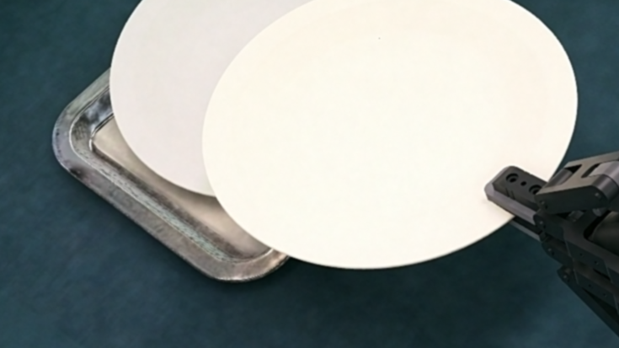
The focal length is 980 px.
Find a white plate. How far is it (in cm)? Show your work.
Pixel: (370, 89)
Edge pixels: (205, 170), (575, 77)
Apparent span = √((575 − 205)² + (170 − 77)²) = 382 px
Real span ≈ 21.0 cm
Depth = focal length × real span / apparent span = 980 × 21.0 / 382 = 53.9 cm
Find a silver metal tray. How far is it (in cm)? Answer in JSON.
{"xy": [123, 196], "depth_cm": 60.5}
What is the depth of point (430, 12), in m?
0.586
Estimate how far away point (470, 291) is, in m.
0.573
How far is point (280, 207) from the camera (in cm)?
52.1
